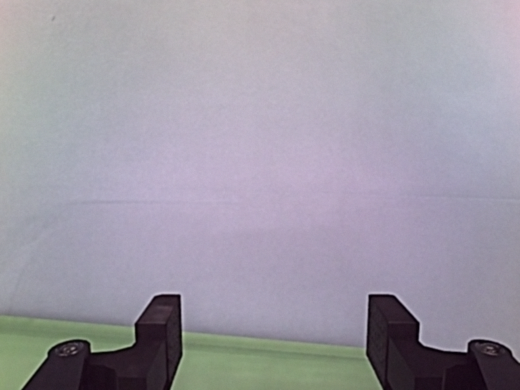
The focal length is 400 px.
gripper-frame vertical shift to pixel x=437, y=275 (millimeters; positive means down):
+18
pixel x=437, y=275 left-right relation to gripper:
right
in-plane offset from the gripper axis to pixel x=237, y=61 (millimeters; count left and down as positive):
+19, -100
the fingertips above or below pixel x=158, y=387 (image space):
above
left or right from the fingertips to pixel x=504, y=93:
right
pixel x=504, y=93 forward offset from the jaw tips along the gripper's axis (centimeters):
18.2
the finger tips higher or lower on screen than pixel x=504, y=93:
lower
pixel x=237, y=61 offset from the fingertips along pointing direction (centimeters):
16.8
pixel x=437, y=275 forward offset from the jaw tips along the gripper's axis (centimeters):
9.1
